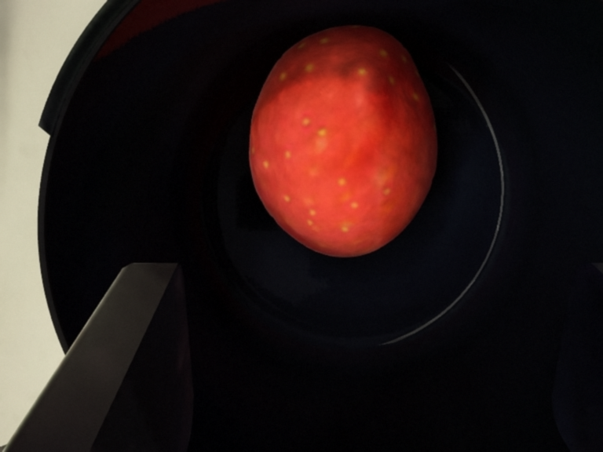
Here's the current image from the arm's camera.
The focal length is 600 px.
The point at [362, 161] from the red fruit seen at [362, 139], distance? (Unit: centimetres) Answer in JSON.
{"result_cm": 0.5}
Need the farther of the point at [30, 398] and the red fruit seen at [362, 139] from the camera. Answer in JSON.
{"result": "point at [30, 398]"}
Check whether the distance from the camera to the point at [362, 161] exceeds 18 centimeters. Answer in JSON.
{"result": false}
How far from the camera would you say the point at [246, 431] is? (Unit: centimetres) Answer in JSON.
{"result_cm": 13.9}
Identify the one closer to the camera: the point at [173, 449] or the point at [382, 145]. Answer in JSON.
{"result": "point at [173, 449]"}
Could you estimate how far the point at [362, 246] is from the camera? (Unit: centimetres) Answer in JSON.
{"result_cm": 14.8}
In this picture, how far from the camera is the point at [485, 355]? (Unit: centimetres) Answer in JSON.
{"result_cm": 16.1}
